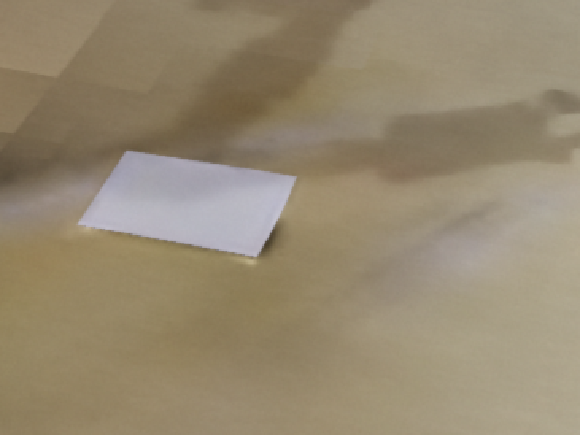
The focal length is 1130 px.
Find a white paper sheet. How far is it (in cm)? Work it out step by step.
Position in the image: (162, 208)
Opposite edges: (103, 185), (279, 217)
Size in pixels = sqrt((279 - 103)^2 + (217 - 185)^2) = 179 px
Physical size: about 21.2 cm
Distance = focal length * physical size / size in pixels = 1130 * 21.2 / 179 = 133.8 cm
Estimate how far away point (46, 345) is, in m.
1.144
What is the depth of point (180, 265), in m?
1.226
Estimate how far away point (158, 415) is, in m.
1.073
